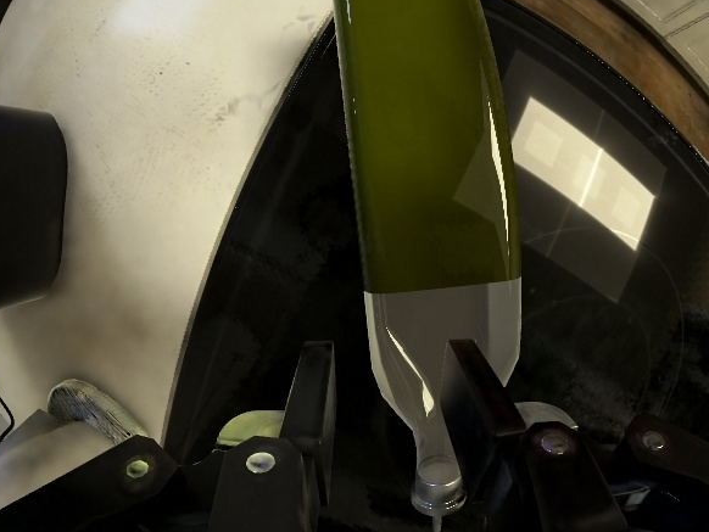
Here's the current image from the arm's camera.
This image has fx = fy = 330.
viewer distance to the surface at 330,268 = 0.164 m.
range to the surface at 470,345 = 0.077 m.
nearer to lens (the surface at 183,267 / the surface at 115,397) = The surface at 183,267.
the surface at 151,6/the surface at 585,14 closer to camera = The surface at 151,6.
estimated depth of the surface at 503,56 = 0.137 m.
